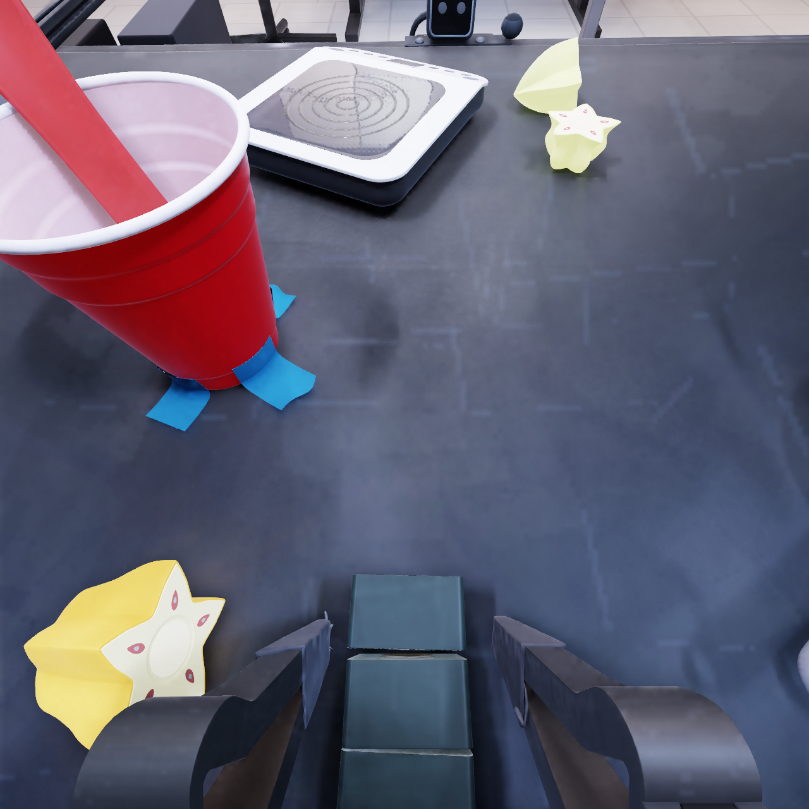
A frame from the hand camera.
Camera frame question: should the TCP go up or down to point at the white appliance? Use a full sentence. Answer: In image space, the end effector points at the white appliance after moving up.
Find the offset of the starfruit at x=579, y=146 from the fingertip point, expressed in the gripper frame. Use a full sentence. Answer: The arm brings its fingertips to the starfruit at x=579, y=146 by translating the gripper 12.0 cm right, 25.9 cm up and 14.7 cm forward.
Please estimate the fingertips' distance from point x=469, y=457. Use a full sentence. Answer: Measured at the fingertips, my distance to point x=469, y=457 is 8.1 cm.
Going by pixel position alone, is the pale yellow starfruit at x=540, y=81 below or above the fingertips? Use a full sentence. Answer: In the picture, the pale yellow starfruit at x=540, y=81 is above the fingertips.
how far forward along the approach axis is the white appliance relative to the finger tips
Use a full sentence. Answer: The fingertips would draw even with the white appliance after a forward move of 14.6 cm.
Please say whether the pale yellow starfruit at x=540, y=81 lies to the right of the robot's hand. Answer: Yes
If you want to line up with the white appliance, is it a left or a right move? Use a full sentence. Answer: The side of the gripper that the white appliance is on is the left.
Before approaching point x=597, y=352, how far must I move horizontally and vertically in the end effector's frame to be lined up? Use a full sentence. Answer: To center point x=597, y=352 on the tool axis, the gripper moves 10.3 cm right and 10.9 cm up.
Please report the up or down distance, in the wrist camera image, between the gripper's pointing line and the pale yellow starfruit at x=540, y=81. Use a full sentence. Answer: The up/down offset of the pale yellow starfruit at x=540, y=81 from the tool axis, in the end effector's frame, is 33.9 cm up.
